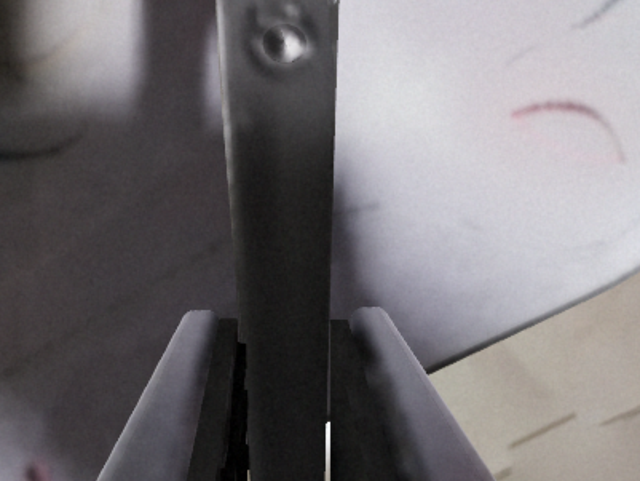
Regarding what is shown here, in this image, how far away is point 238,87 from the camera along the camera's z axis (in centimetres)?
10.0

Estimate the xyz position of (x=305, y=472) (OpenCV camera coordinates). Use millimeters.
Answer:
(-2, 26, 88)

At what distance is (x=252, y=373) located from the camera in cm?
9.0

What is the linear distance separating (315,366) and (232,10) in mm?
48

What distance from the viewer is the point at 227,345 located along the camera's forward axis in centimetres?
7.8

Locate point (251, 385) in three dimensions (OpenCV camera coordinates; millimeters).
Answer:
(-8, 17, 90)

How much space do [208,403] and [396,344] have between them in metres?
0.020

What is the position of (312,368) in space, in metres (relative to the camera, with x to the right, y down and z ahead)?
(-0.001, 0.015, 0.091)

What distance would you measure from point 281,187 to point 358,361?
29 mm

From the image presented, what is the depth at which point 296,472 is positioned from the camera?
87 millimetres

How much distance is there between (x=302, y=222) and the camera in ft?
0.312

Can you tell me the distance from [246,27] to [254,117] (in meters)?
0.013

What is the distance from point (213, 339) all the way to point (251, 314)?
0.49 inches

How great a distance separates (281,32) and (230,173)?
0.067ft

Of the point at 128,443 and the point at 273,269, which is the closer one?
the point at 128,443

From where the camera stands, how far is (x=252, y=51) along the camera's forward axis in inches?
3.98

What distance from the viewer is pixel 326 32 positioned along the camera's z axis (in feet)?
0.336

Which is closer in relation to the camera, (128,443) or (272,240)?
(128,443)

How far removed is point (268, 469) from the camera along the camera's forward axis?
8.7cm

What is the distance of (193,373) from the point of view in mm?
69

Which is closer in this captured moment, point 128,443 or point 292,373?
point 128,443
